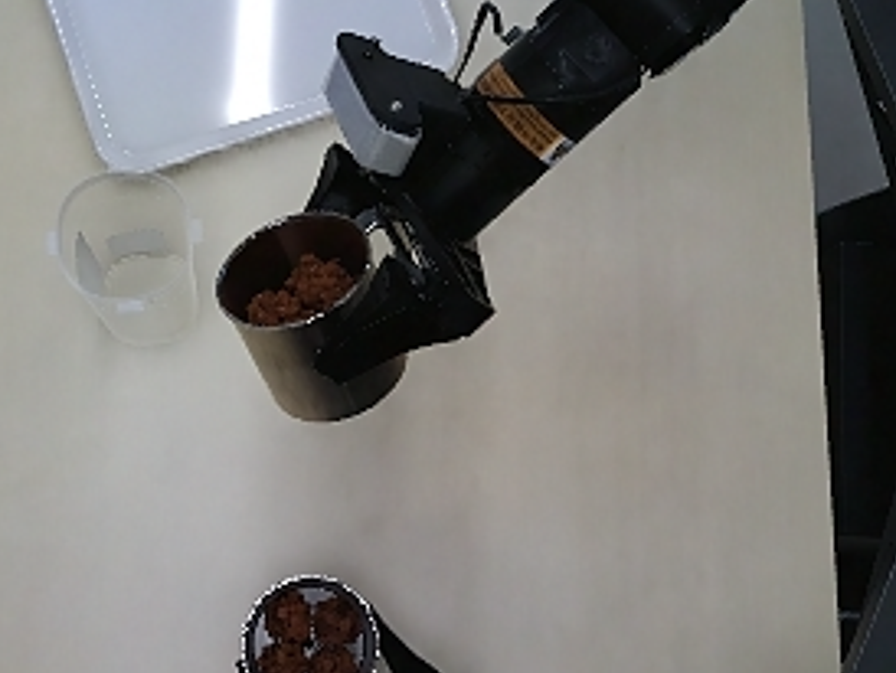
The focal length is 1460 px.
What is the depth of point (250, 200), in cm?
101.1
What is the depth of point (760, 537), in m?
0.971
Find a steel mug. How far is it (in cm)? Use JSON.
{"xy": [299, 344], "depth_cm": 72.4}
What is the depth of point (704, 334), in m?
0.996
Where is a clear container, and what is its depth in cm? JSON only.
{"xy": [116, 213], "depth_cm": 90.5}
